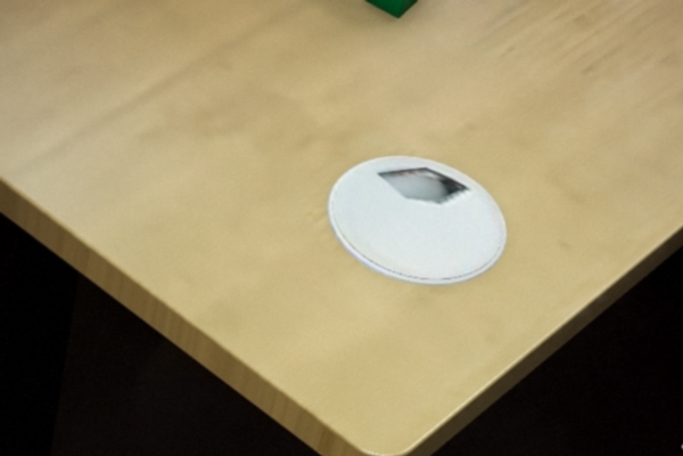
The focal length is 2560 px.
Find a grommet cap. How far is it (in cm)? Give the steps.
Location: (394, 228)
Edges: (335, 191), (499, 245)
Size in the image = sqrt((499 - 335)**2 + (245 - 191)**2) = 173 px
Physical size ~ 8.9 cm
Distance = focal length * physical size / size in the image = 2560 * 8.9 / 173 = 131.7 cm
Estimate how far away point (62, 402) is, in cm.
222.3
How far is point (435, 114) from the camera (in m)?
1.381
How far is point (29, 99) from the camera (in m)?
1.321
